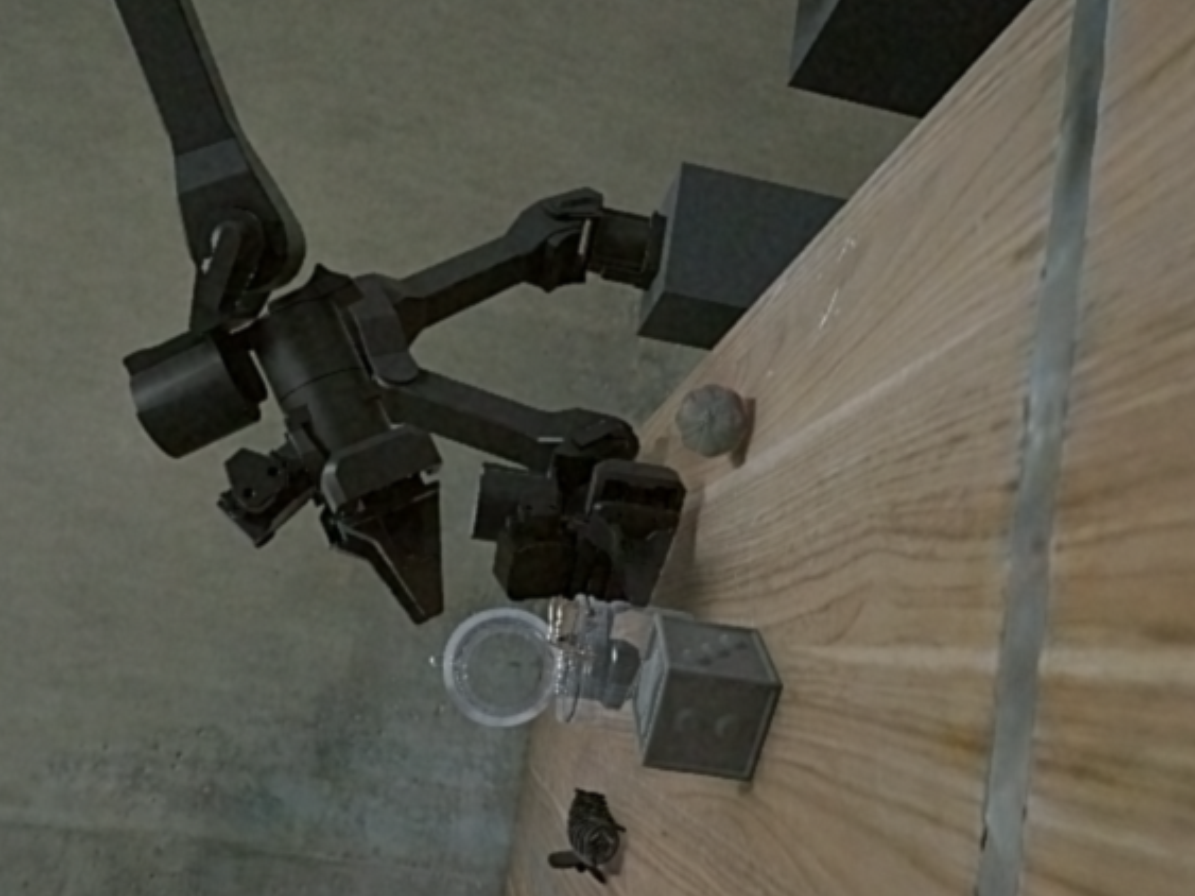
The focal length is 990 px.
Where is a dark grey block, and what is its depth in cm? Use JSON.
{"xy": [709, 684], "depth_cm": 44.6}
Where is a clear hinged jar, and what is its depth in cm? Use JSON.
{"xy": [603, 661], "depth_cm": 58.4}
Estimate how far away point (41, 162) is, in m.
1.473
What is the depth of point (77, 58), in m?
1.495
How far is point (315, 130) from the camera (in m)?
1.536
